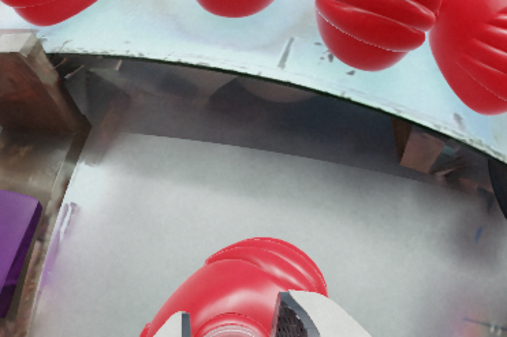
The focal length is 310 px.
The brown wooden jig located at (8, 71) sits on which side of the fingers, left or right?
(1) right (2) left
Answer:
(2)
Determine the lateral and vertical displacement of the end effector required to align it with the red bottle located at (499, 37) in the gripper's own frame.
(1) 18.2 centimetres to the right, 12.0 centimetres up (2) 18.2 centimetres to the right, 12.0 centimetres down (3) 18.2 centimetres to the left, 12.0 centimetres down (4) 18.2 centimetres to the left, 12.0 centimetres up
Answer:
(1)
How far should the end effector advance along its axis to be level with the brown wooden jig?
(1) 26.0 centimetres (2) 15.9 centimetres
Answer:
(2)
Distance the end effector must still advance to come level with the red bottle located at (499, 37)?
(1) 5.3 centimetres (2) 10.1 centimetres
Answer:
(2)
